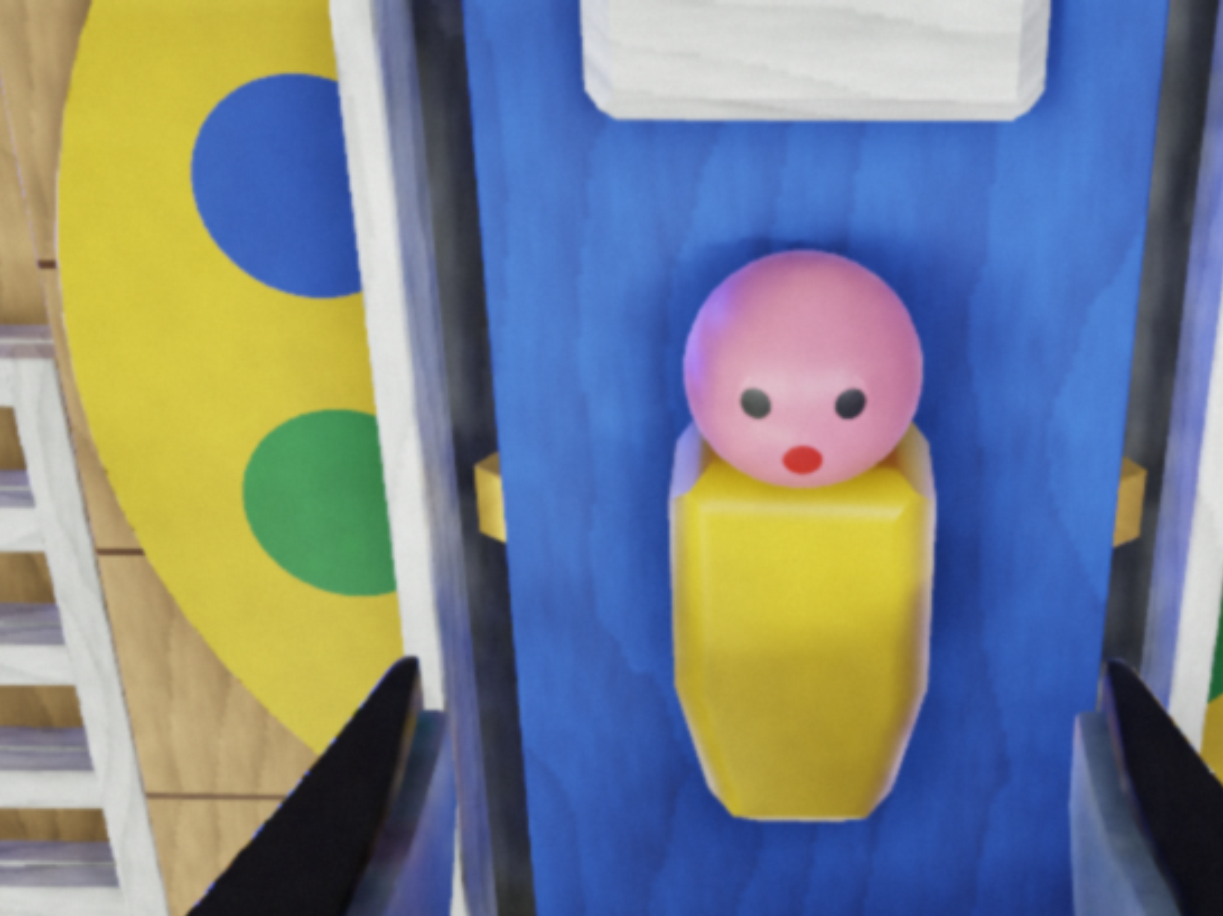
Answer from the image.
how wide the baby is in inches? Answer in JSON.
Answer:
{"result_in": 0.7}
